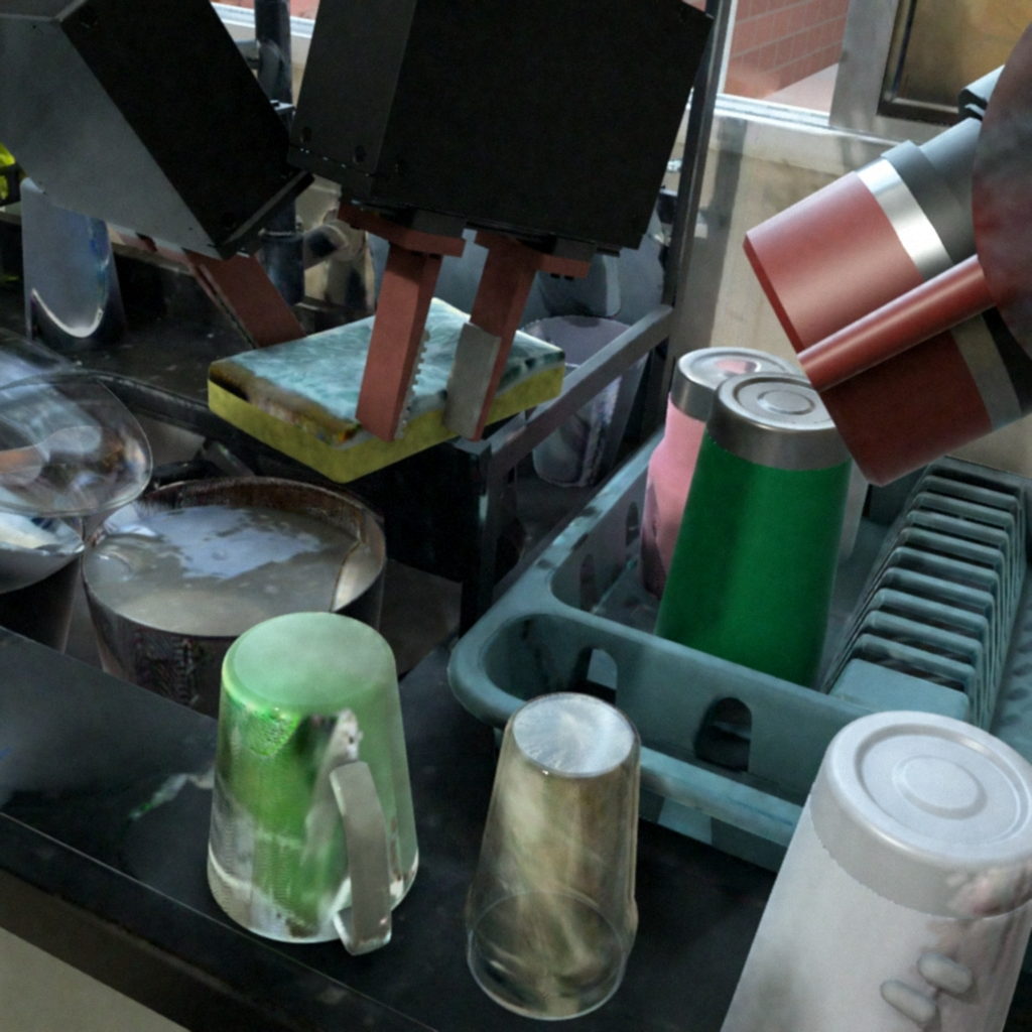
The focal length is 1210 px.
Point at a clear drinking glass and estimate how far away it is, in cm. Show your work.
Position in the image: (535, 860)
Endpoints: (549, 1019), (555, 693)
Span in pixels = √((555 - 549)² + (1019 - 693)²) = 326 px
True span ≈ 13.1 cm
Depth = focal length · true span / span in pixels = 1210 · 13.1 / 326 = 48.6 cm
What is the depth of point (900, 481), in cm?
80.3
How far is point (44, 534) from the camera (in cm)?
84.3
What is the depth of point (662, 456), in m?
0.70
